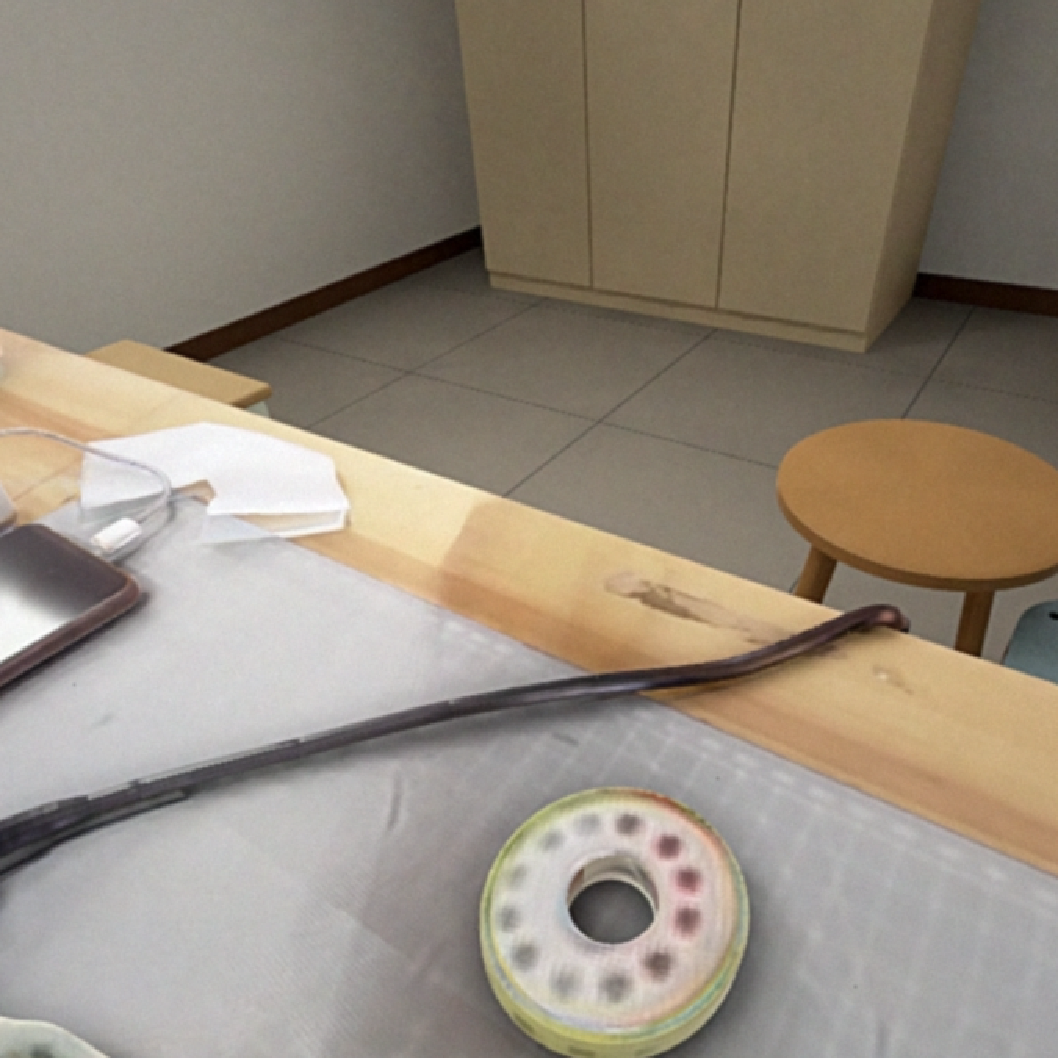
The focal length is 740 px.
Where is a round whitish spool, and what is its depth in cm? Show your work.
Location: (620, 986)
Edge pixels: (480, 924), (747, 924)
Size in the image = 747 − 480 = 267 px
Real size ≈ 5.5 cm
Distance from the camera = focal length × real size ÷ size in the image = 740 × 5.5 ÷ 267 = 15.2 cm
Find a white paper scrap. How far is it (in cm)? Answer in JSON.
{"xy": [263, 484], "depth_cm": 30.8}
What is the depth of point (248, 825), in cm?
18.8
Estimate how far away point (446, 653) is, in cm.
23.2
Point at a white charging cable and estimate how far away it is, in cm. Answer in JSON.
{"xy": [110, 543], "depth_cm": 27.1}
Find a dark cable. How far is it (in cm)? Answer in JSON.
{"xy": [808, 640], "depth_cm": 22.4}
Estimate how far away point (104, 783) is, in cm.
20.0
